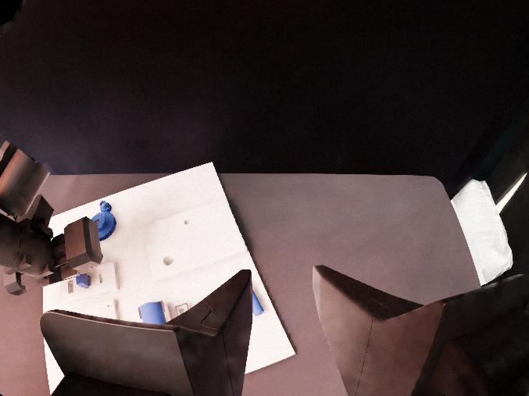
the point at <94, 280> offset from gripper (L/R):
left: 10.8 in
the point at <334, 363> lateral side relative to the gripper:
right
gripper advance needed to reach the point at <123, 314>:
8.0 in
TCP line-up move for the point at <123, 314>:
left: 8.4 in; down: 7.2 in
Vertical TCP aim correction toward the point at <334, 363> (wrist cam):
down
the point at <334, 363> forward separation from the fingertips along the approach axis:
5.9 in
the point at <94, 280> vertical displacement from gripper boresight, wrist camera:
down: 5.9 in
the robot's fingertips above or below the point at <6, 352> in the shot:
above
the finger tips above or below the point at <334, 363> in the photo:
above
